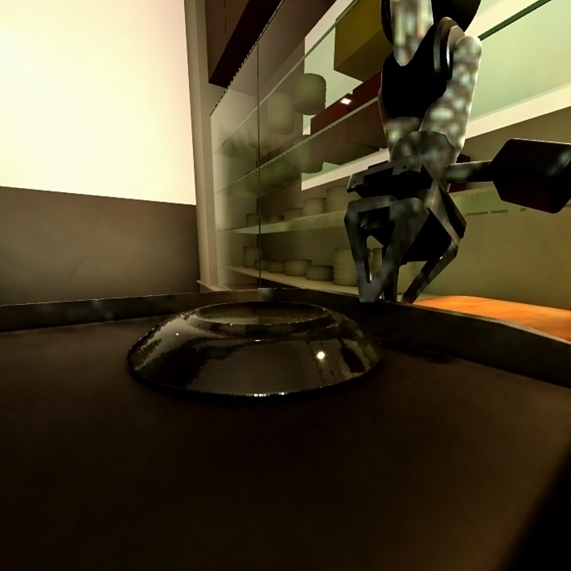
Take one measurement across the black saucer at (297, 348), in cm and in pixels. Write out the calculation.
True size ≈ 13.9 cm
Edges: (129, 349), (383, 349)
Size in the image = 383 − 129 = 254 px
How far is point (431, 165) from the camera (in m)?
0.231
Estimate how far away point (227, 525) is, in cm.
6.5
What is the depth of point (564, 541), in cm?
5.6
